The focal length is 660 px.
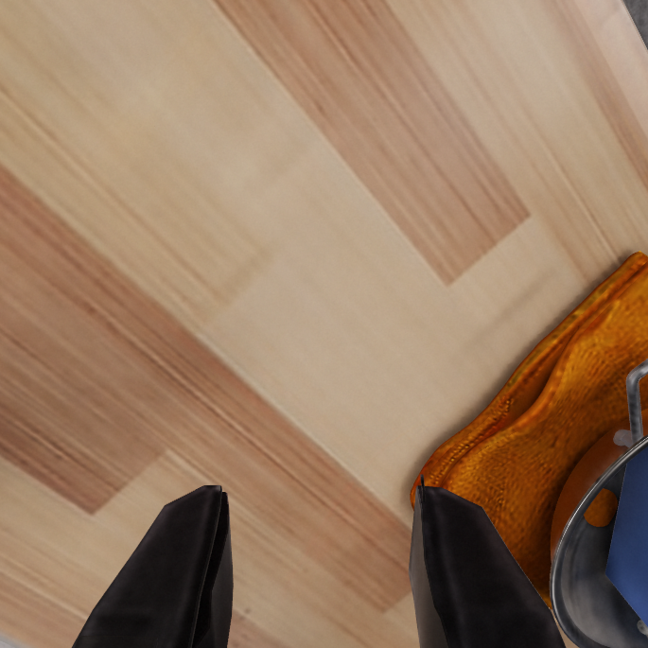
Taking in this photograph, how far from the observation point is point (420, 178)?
17.1 centimetres

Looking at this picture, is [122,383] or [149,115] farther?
[122,383]

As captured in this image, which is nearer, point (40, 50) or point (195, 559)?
point (195, 559)

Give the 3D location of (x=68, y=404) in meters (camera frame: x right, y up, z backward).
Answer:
(-0.068, -0.021, -0.175)

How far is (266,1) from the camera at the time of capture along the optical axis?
0.479ft

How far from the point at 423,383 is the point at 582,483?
0.052 m

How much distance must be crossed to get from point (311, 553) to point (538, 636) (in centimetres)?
13.0

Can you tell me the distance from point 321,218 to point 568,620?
137 millimetres

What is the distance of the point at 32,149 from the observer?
0.487 feet

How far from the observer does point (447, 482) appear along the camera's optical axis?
0.202 metres

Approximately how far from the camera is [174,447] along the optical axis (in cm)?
18.8

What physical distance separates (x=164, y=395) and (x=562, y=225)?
0.121 metres

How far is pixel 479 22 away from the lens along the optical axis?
158mm

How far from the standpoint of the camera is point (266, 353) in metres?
0.182

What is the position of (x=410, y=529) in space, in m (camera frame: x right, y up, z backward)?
(0.029, -0.068, -0.220)

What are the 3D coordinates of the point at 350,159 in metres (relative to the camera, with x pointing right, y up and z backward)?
(0.007, 0.041, -0.165)

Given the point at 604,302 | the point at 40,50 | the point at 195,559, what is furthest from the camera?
the point at 604,302

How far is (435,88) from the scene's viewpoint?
0.532ft

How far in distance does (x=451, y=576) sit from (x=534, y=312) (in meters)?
0.110

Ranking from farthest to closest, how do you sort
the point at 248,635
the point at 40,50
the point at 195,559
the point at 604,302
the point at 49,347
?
the point at 248,635
the point at 604,302
the point at 49,347
the point at 40,50
the point at 195,559

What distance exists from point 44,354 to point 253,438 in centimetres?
6.1

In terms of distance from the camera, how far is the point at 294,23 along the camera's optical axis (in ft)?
0.489

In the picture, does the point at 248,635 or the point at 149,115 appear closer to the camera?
the point at 149,115
